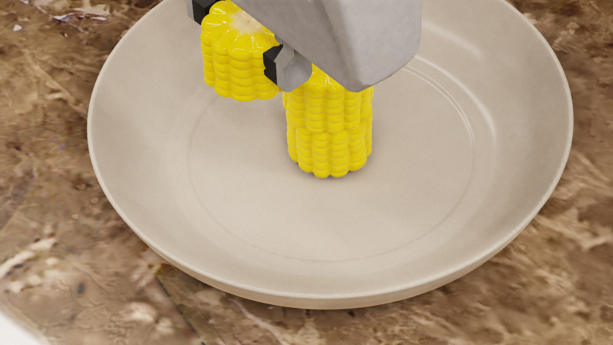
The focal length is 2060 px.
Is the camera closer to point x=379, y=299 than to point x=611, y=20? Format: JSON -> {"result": true}
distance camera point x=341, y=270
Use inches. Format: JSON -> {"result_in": 40.3}
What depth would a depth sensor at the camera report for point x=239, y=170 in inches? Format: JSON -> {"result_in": 42.3}
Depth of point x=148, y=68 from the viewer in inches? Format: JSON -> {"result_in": 43.5}
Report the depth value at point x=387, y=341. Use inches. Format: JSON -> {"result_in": 39.4}
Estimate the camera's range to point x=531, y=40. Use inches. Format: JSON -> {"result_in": 43.0}
